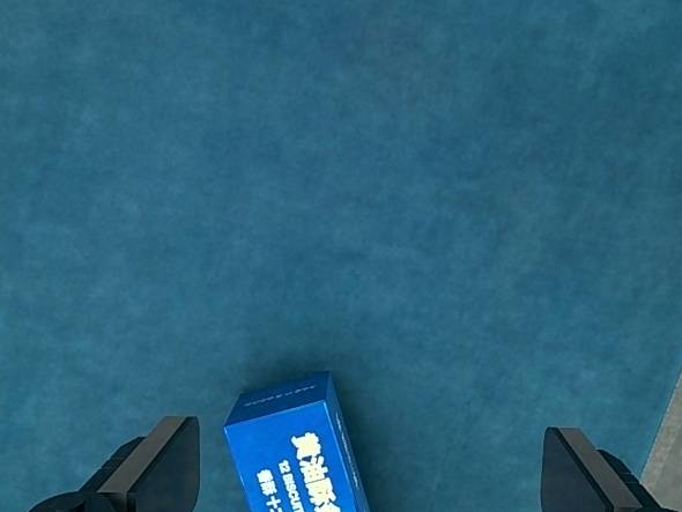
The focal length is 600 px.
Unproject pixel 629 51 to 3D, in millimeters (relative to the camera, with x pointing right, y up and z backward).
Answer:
(155, 110, -317)

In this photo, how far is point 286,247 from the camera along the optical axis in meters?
0.341

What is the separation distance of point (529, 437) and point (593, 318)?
0.260ft

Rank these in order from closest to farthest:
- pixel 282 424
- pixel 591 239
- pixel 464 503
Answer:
pixel 282 424, pixel 591 239, pixel 464 503

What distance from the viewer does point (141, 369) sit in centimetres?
35.5

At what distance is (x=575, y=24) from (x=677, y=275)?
0.151 m

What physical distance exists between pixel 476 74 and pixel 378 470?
23.3cm

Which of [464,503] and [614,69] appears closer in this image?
[614,69]

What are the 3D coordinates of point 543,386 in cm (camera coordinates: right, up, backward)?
(11.8, -7.6, -34.4)

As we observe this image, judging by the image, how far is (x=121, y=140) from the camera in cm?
33.7

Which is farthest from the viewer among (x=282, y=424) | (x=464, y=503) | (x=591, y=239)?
(x=464, y=503)

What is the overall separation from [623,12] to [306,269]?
22.1 cm

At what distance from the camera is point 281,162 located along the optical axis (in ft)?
1.097

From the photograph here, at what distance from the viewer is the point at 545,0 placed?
316 millimetres

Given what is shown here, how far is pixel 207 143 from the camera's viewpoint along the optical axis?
1.100 ft

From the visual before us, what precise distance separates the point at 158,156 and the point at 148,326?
0.315 feet

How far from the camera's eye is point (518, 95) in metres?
0.323

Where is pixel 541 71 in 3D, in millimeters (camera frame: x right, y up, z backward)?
(108, 100, -320)

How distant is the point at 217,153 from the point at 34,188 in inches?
4.07

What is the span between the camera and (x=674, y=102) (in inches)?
12.55

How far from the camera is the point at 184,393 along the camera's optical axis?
0.356 m

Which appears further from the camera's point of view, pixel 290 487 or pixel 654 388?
pixel 654 388
